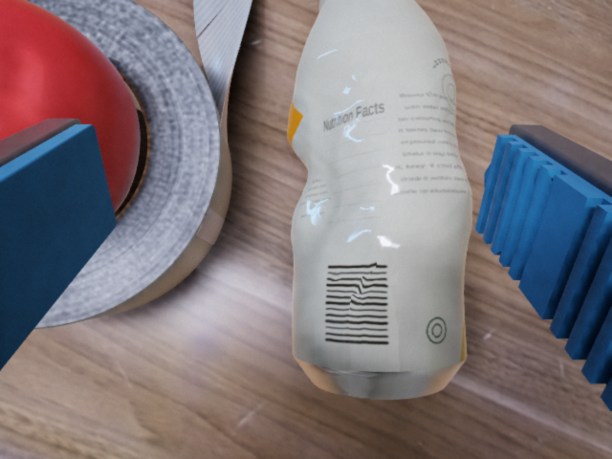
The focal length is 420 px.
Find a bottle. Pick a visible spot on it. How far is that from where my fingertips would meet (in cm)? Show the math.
Where the fingertips would meet: at (297, 179), depth: about 8.4 cm
Bottle: at (398, 149), depth: about 13.7 cm
Ahead = object depth - fingertip depth = 13.7 - 8.4 = 5.3 cm
Right of the fingertips: about 3.2 cm
Down from the fingertips: about -1.6 cm
Distance = sqrt(ahead^2 + right^2 + down^2) = sqrt(5.3^2 + 3.2^2 + (-1.6)^2) = 6.4 cm
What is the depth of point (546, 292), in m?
0.06
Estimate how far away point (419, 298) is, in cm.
13.5
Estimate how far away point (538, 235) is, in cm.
6.4
